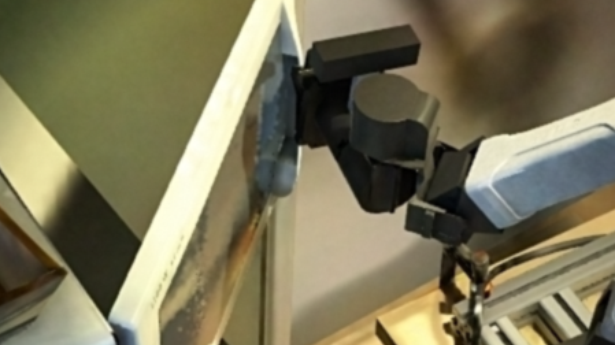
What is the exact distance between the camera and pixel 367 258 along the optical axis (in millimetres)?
2950

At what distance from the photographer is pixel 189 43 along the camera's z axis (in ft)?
7.665

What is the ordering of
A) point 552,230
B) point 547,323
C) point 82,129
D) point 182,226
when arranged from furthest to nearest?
point 552,230, point 82,129, point 547,323, point 182,226

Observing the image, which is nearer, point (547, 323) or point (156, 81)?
point (547, 323)

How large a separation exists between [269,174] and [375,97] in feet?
0.932

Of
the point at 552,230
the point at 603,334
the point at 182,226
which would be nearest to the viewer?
the point at 182,226

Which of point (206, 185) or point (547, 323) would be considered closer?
point (206, 185)

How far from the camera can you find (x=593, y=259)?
2093 mm

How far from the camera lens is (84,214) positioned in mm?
1959

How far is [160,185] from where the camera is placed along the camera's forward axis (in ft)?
8.160

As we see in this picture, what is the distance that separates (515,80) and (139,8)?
81.2 cm

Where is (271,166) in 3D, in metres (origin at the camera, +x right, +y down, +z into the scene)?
(-0.034, -0.006, 1.865)

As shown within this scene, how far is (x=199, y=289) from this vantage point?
1.641 m

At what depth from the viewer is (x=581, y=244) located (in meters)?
2.096

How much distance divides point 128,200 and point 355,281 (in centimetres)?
60.6

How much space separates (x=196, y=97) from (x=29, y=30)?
0.319 m

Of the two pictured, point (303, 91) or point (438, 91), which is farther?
point (438, 91)

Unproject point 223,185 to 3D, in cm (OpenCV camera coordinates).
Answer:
(-7.2, 1.1, 166.3)

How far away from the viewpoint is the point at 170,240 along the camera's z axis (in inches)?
60.69

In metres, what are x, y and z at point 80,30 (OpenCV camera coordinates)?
(-0.260, -0.162, 2.204)

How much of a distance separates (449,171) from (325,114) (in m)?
0.127

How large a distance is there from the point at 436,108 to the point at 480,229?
4.36 inches

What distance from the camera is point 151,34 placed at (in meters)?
2.284
